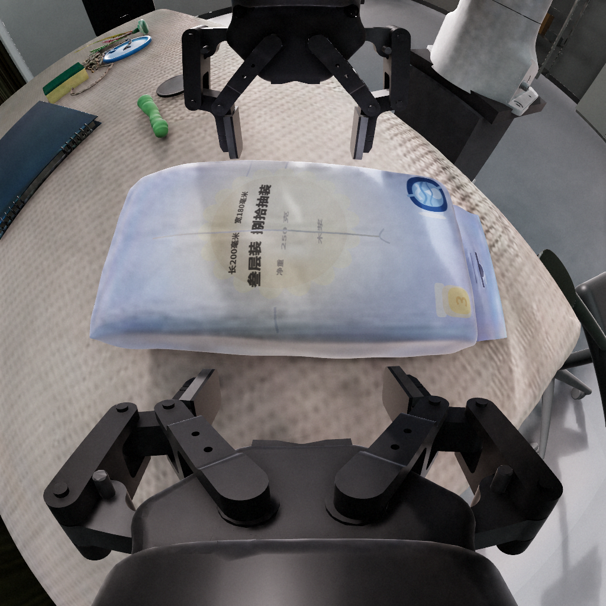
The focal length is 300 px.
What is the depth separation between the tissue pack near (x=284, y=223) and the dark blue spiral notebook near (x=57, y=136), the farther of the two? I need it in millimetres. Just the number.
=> 109
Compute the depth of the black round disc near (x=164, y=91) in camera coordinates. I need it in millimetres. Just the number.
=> 283
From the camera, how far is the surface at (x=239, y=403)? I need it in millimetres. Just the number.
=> 178
